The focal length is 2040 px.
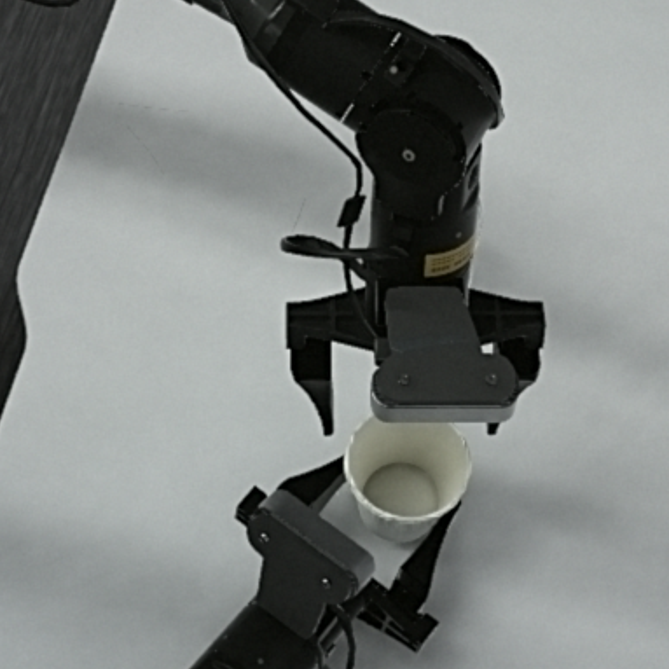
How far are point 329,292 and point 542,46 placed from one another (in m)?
0.251

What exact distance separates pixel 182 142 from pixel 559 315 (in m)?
0.291

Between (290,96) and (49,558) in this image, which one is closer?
(290,96)

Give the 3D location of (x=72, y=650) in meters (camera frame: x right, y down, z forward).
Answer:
(-0.166, 0.200, 1.294)

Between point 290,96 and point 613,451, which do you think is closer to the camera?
point 290,96

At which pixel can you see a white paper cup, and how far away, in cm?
[397,479], 133.1 cm

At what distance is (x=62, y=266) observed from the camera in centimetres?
139.5

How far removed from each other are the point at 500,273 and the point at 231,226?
0.189 meters

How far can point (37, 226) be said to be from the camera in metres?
1.406

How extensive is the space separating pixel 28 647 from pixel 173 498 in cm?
13.3

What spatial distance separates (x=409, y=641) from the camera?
125.9 centimetres

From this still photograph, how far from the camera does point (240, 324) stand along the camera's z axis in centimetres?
138.3

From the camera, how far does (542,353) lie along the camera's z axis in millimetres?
1382

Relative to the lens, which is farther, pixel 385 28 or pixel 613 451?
pixel 613 451

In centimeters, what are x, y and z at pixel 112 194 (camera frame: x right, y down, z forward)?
(-15.4, -9.7, 141.7)

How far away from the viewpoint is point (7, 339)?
217.5 cm

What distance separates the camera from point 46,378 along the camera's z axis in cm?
136.4

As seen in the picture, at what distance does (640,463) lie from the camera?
53.32 inches
